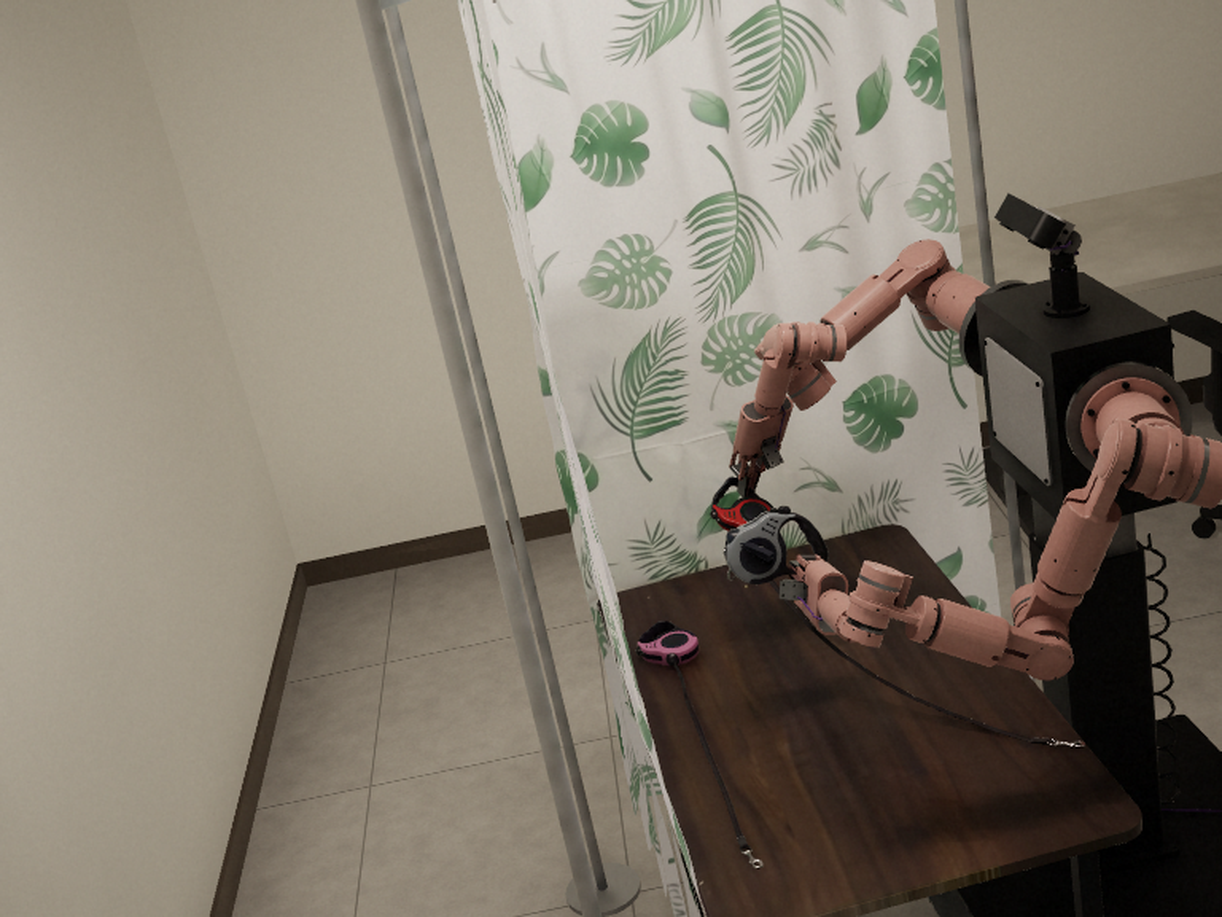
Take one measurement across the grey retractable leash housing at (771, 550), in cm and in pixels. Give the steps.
Physical span ≈ 9.7 cm
Opposite edges: (757, 515), (782, 574)
Span in pixels = √((782 - 757)² + (574 - 515)²) = 64 px
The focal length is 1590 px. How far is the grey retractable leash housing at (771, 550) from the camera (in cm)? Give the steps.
Distance = focal length · physical span / span in pixels = 1590 · 9.7 / 64 = 241.0 cm
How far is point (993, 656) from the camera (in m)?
2.078
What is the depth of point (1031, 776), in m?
2.226
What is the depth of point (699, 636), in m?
2.756
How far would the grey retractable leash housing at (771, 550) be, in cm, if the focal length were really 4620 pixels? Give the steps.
Distance = focal length · physical span / span in pixels = 4620 · 9.7 / 64 = 700.2 cm
